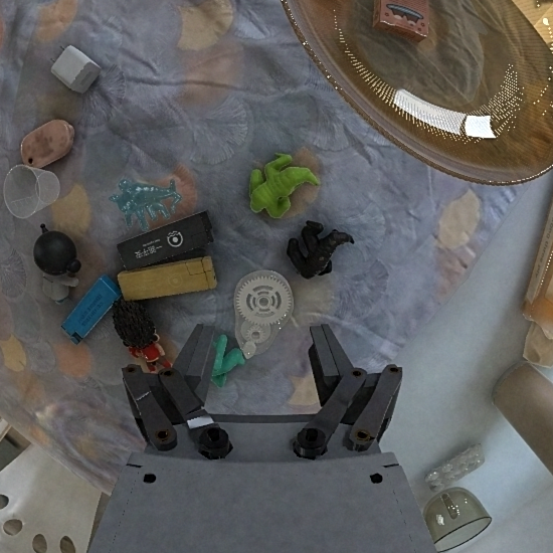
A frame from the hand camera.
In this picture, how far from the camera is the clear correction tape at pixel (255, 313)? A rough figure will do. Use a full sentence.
The clear correction tape at pixel (255, 313) is at a depth of 10 in.
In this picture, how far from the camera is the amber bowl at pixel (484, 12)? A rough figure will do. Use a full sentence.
The amber bowl at pixel (484, 12) is at a depth of 7 in.
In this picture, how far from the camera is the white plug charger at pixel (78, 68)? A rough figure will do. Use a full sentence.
The white plug charger at pixel (78, 68) is at a depth of 7 in.
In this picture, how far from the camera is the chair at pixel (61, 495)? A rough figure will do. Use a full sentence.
The chair at pixel (61, 495) is at a depth of 19 in.
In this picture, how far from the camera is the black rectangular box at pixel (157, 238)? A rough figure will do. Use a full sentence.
The black rectangular box at pixel (157, 238) is at a depth of 9 in.
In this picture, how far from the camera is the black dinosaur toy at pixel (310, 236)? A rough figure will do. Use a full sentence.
The black dinosaur toy at pixel (310, 236) is at a depth of 9 in.
